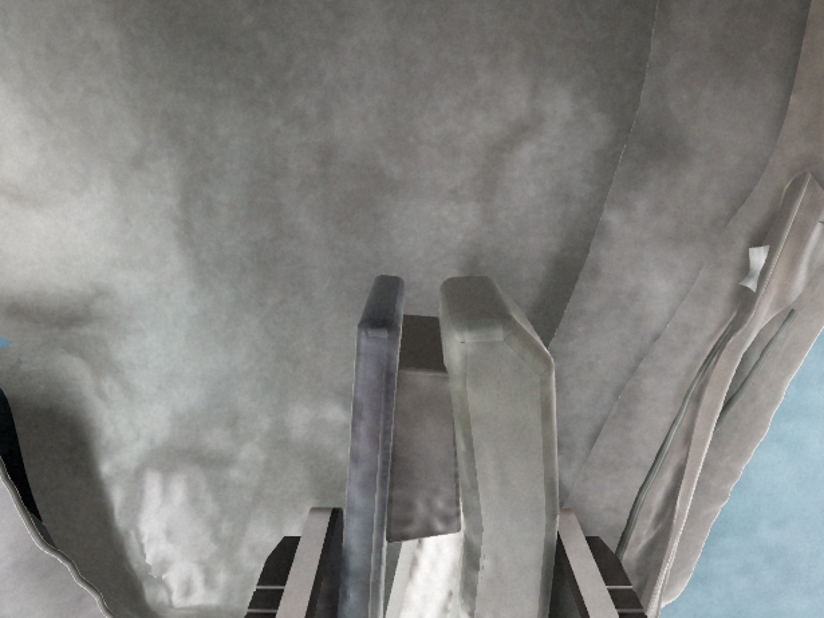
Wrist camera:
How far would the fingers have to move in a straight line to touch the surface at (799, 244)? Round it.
4 inches
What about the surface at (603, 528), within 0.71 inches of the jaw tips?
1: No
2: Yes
1
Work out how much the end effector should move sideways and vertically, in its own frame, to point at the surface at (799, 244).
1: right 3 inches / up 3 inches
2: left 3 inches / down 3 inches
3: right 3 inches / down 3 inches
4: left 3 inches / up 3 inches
1
